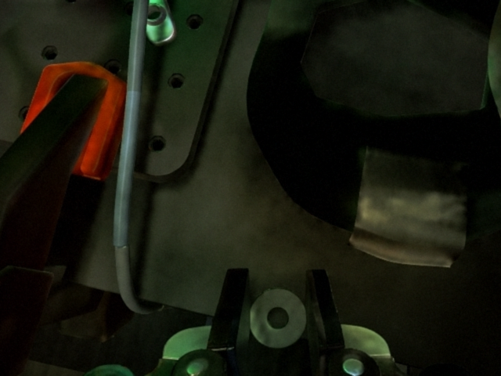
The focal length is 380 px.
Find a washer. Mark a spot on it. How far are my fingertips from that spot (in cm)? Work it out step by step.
Where the fingertips would meet: pixel (277, 292), depth ≈ 13.1 cm
Washer: pixel (272, 338), depth ≈ 13.0 cm
Forward = object depth − fingertip depth = 13.0 − 13.1 = -0.1 cm
Right of the fingertips ≈ -0.2 cm
Down from the fingertips ≈ 1.5 cm
Total distance = √(forward² + right² + down²) = √((-0.1)² + (-0.2)² + 1.5²) = 1.5 cm
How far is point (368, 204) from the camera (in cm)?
14.0
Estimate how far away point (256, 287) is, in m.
0.144
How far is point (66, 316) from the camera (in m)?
0.156
